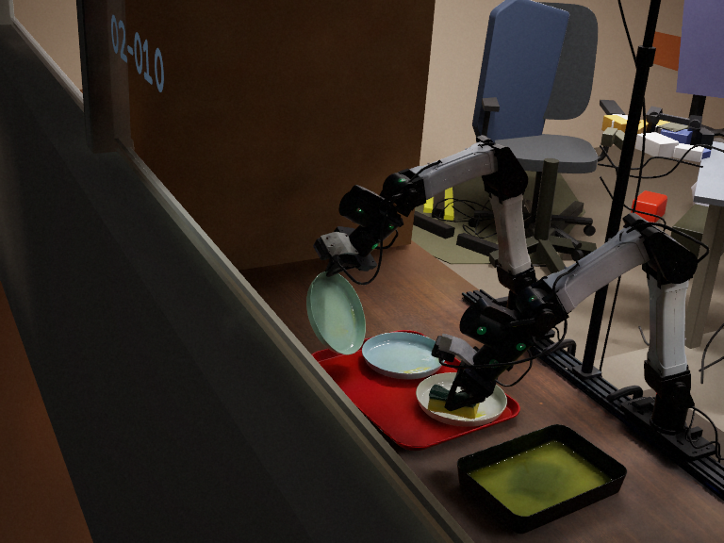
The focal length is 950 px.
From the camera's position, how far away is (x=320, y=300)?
201.8 cm

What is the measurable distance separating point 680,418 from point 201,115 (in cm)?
126.7

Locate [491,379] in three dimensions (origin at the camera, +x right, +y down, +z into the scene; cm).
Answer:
(23.1, 19.3, 170.3)

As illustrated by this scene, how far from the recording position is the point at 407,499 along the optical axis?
43.01 inches

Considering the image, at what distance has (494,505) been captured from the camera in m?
1.620

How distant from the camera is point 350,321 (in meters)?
2.083

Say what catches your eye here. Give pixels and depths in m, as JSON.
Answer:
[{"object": "light blue plate", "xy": [412, 353], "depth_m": 2.129}, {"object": "pale green plate", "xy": [332, 312], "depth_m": 2.040}, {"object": "black tray", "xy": [571, 483], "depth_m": 1.713}]

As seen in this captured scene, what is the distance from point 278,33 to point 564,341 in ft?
3.226

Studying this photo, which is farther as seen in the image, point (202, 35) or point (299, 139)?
point (299, 139)

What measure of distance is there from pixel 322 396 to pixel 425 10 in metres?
1.425

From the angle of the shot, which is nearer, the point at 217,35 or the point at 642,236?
the point at 642,236

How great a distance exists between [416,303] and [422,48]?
661mm

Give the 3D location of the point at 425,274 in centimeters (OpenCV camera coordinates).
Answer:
(16.9, 0.9, 253.6)

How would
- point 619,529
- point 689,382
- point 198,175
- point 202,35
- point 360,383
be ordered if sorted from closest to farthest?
point 619,529
point 689,382
point 360,383
point 202,35
point 198,175

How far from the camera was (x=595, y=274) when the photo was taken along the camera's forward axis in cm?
163.7

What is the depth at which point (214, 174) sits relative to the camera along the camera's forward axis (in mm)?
2351

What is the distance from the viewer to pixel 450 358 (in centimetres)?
171.9

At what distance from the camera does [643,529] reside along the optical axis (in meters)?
1.623
